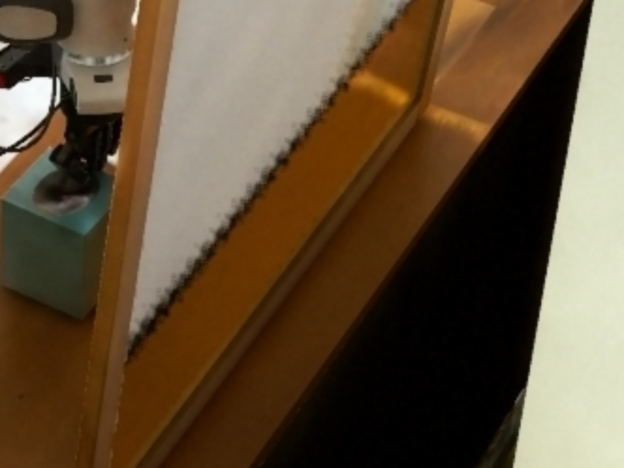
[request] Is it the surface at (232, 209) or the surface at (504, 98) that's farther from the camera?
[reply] The surface at (504, 98).
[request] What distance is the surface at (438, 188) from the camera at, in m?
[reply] About 3.38 m.
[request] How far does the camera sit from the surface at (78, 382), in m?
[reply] About 3.09 m.
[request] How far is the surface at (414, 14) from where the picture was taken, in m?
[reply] About 3.25 m.
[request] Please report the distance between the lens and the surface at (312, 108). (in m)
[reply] About 2.99 m.
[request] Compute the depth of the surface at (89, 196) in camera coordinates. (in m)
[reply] About 3.13 m.
